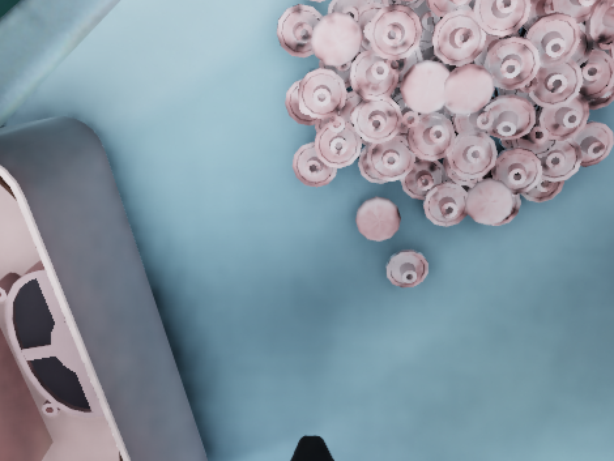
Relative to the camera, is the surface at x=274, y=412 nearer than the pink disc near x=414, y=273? no
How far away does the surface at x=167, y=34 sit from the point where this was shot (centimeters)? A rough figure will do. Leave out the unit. 17
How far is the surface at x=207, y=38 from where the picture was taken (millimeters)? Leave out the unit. 174
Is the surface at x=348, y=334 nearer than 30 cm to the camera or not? yes
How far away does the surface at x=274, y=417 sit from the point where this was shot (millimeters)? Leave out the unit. 230
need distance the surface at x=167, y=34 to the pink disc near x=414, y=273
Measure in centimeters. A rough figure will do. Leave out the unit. 12
